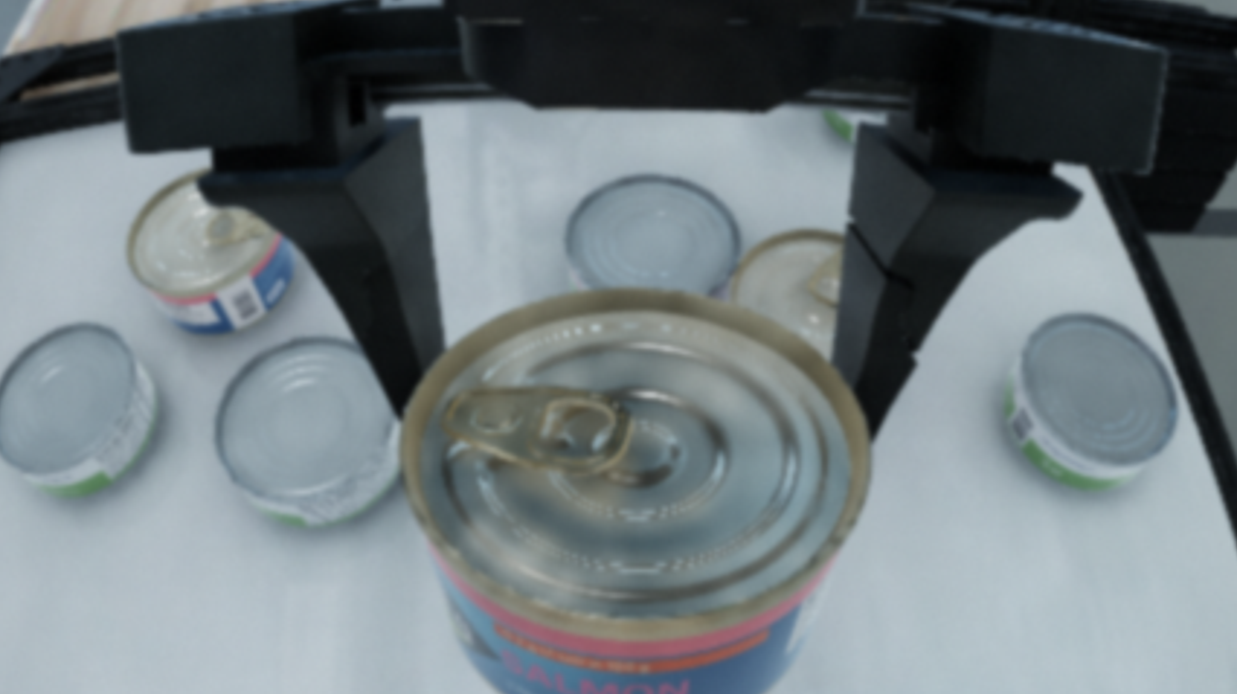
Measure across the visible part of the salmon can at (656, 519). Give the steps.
True size ≈ 8.3 cm
Endpoints: (403, 412), (826, 592)
Size in the image = √((826 - 403)² + (592 - 412)²) = 460 px
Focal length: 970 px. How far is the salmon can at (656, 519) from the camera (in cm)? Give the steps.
Depth = focal length · true size / size in the image = 970 · 8.3 / 460 = 17.5 cm
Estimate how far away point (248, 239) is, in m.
0.450
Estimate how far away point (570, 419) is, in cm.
18.4
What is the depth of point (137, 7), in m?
0.620
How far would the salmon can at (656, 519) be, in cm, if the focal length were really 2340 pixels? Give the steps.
Depth = focal length · true size / size in the image = 2340 · 8.3 / 460 = 42.2 cm
